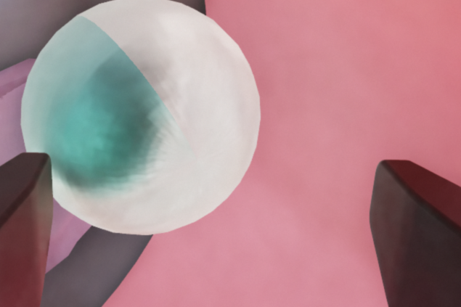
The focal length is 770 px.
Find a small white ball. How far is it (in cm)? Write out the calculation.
Pixel: (123, 146)
Opposite edges: (82, 12), (202, 217)
Span in the image = sqrt((202 - 82)^2 + (217 - 12)^2) = 238 px
Real span ≈ 3.9 cm
Depth = focal length * real span / span in the image = 770 * 3.9 / 238 = 12.6 cm
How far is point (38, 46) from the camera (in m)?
0.152
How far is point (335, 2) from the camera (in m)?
0.133
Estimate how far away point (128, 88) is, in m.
0.115
